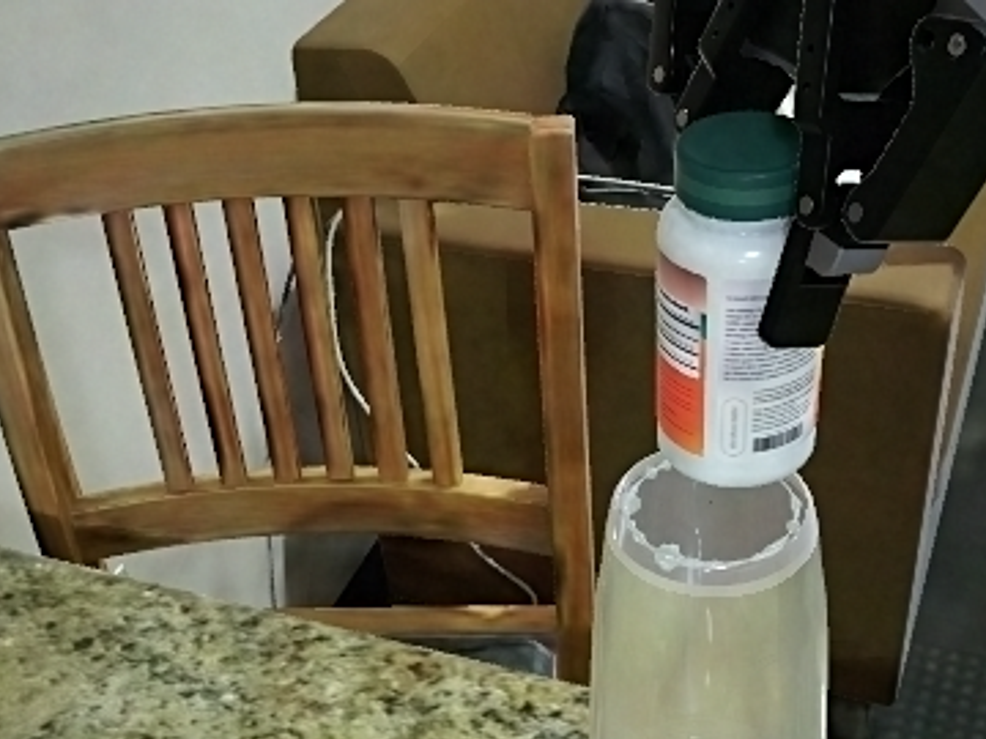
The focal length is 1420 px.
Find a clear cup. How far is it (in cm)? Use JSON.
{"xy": [743, 625], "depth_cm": 46.2}
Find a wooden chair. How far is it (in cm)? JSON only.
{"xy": [56, 176], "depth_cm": 104.1}
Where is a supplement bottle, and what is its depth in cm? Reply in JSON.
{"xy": [757, 422], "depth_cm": 42.4}
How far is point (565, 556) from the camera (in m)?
1.153
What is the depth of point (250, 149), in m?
1.033
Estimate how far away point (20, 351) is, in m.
1.098
